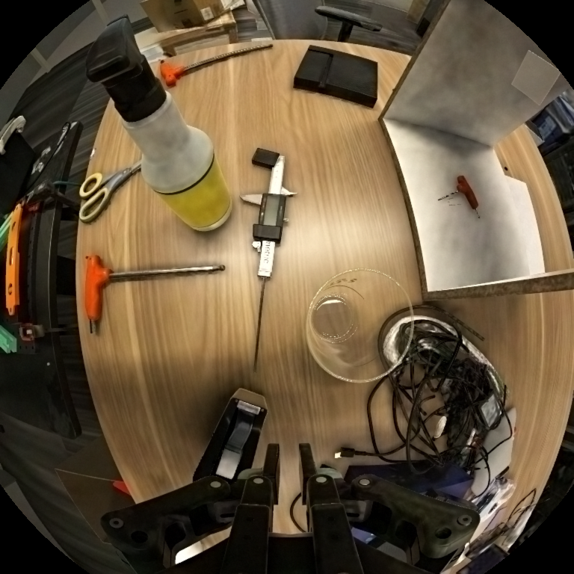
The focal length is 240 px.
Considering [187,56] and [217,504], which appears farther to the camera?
[187,56]

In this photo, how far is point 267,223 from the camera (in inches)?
11.11

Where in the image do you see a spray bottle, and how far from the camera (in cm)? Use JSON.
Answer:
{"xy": [179, 146], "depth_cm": 14.4}

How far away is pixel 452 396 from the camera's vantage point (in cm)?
27.6

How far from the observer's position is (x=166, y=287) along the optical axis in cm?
28.5

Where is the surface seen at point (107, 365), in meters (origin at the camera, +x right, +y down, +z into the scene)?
(-0.262, 0.116, 0.270)

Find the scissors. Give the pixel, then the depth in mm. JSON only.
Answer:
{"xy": [119, 178], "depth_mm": 283}

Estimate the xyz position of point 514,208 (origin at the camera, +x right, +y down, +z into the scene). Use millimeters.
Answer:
(461, -158, 311)

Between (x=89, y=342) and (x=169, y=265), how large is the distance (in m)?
0.185

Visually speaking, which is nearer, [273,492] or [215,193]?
[273,492]

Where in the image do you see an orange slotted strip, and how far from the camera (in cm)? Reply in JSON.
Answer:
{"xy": [17, 273], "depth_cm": 20.7}

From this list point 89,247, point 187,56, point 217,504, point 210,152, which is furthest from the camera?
point 187,56

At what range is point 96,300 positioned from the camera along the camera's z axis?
0.261 meters

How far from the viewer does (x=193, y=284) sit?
11.30 inches

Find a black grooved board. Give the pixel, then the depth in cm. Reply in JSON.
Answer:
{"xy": [338, 81], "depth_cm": 30.0}

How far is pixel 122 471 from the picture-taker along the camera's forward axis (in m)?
0.253

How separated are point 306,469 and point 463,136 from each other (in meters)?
0.562

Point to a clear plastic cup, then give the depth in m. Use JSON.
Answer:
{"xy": [365, 348], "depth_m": 0.234}

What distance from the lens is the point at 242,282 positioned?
0.290 meters

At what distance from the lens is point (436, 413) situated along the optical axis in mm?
256

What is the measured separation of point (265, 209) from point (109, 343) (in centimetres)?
29.0

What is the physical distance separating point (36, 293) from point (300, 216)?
0.451 metres
